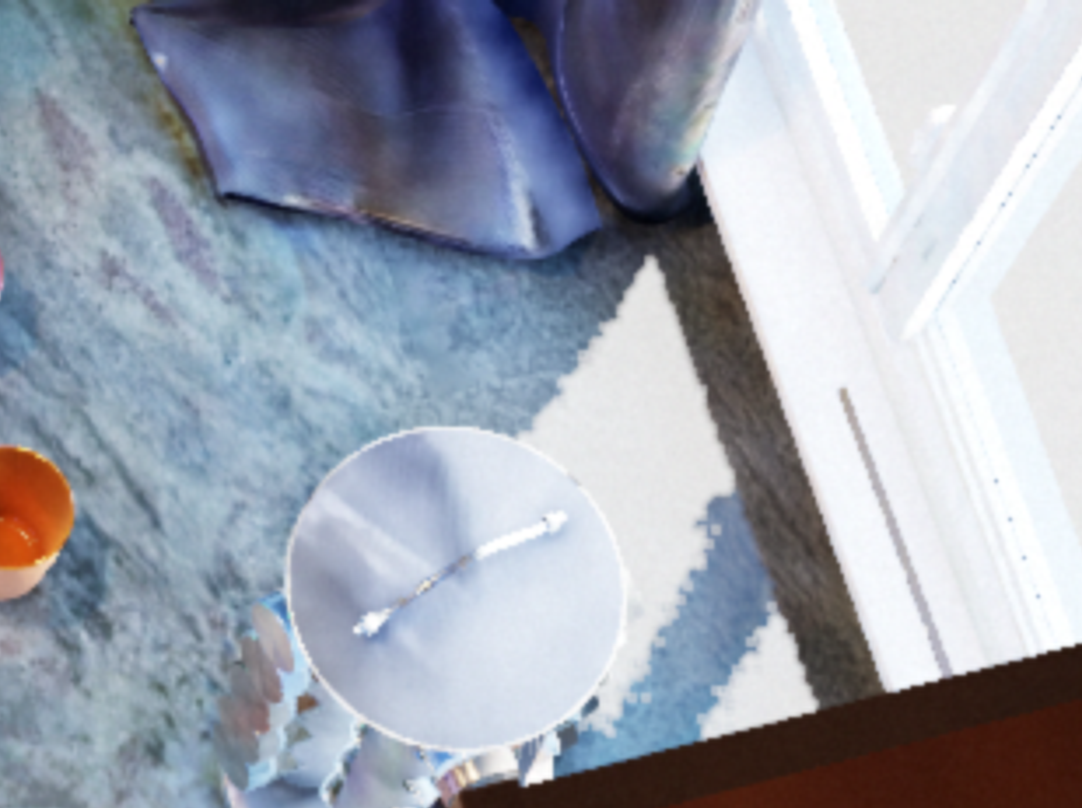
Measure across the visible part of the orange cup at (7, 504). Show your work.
Actual span ~ 9.0 cm
Edge pixels: (7, 445), (7, 598)
Span in the image = 598 - 445 = 153 px
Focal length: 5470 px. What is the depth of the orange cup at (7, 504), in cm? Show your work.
Distance from the camera = focal length * actual span / span in the image = 5470 * 9.0 / 153 = 321.8 cm
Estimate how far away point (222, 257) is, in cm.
330.6
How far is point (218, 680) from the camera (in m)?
3.225
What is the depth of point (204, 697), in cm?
322.0
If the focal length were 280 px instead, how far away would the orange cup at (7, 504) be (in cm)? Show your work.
Distance from the camera = focal length * actual span / span in the image = 280 * 9.0 / 153 = 16.5 cm
